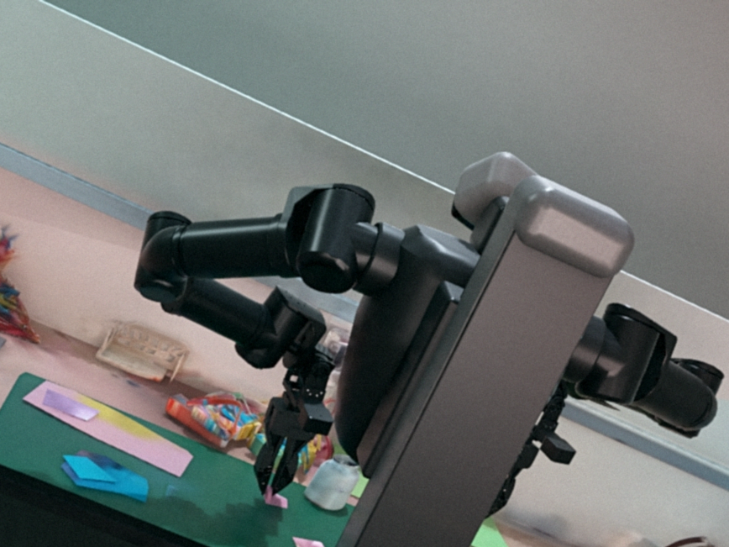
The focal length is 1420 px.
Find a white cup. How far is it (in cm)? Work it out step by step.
Pixel: (343, 480)
Edge pixels: (316, 471), (351, 493)
Size in the image = √((351 − 316)² + (493 − 471)²) = 41 px
Real size ≈ 7.7 cm
Depth = focal length × real size / size in the image = 1420 × 7.7 / 41 = 266.7 cm
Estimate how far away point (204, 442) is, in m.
2.61
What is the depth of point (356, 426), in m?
2.01
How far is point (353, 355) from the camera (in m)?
2.01
